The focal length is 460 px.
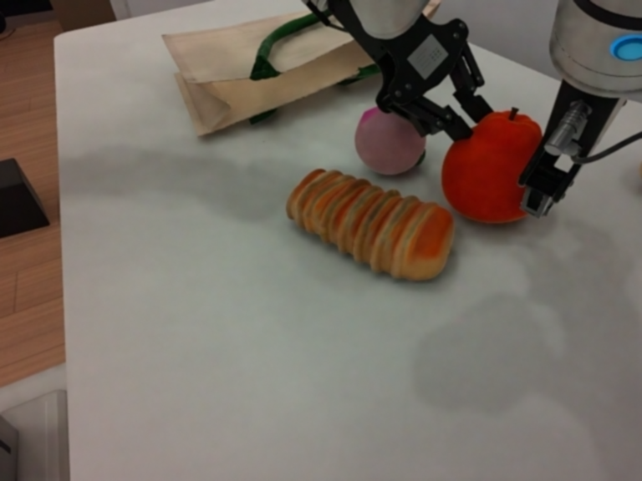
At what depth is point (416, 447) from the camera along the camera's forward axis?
0.248 meters

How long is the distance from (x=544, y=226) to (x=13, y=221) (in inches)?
70.65

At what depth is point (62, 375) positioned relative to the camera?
816mm

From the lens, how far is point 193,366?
300mm

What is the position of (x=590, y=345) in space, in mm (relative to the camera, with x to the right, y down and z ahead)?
(166, 64, 284)

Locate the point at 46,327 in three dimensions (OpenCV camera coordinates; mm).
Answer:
(-788, 251, 1327)

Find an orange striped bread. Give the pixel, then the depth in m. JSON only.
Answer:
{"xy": [407, 230], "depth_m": 0.319}

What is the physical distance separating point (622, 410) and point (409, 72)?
9.91 inches

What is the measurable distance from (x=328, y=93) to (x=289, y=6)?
0.421m

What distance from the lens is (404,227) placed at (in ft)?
1.060

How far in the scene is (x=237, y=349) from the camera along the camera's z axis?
1.005 feet

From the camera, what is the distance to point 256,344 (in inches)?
12.13

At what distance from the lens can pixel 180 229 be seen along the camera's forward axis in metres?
0.409

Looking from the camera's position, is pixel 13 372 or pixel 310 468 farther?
pixel 13 372

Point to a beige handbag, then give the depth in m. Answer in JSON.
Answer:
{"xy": [298, 68], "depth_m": 0.650}

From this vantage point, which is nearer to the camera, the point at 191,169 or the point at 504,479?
the point at 504,479

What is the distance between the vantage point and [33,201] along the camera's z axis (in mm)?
1618

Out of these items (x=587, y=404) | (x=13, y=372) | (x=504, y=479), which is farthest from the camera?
(x=13, y=372)

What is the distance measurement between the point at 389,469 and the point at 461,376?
0.234ft
